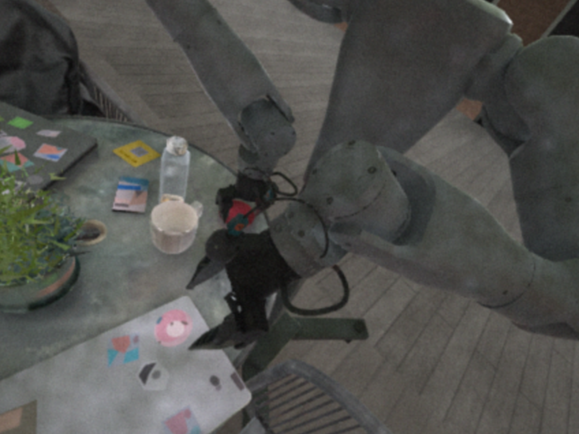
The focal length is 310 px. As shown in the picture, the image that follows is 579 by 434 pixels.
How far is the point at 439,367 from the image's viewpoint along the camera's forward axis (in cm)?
154.6

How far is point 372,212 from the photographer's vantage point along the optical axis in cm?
27.8

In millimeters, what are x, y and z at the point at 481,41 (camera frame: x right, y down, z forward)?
(256, -234, 413)

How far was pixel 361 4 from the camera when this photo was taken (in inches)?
19.04

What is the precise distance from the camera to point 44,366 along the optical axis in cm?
44.4

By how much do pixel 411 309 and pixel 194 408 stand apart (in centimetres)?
156.6

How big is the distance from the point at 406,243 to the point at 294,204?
0.387 ft

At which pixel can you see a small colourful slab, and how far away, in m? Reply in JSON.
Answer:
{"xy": [133, 189], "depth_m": 0.730}

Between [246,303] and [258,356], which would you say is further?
[258,356]

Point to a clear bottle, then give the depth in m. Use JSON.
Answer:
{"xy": [172, 186], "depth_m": 0.650}

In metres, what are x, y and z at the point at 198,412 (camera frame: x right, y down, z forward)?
(-0.134, 0.290, 0.459)

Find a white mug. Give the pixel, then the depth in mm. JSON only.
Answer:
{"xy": [174, 238], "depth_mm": 594}

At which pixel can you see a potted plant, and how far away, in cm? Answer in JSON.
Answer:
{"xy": [25, 281], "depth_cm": 43.7}

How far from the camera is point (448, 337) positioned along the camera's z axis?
1704mm

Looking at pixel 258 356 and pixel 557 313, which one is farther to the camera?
pixel 258 356

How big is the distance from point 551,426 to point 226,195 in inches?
80.60

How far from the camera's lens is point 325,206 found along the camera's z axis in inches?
11.00

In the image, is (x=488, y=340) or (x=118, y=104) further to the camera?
(x=488, y=340)

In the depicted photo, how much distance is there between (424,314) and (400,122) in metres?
1.56

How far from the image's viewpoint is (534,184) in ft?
1.31

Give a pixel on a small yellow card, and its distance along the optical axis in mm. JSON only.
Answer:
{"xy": [139, 150], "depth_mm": 829}

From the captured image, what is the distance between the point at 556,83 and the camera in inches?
15.03
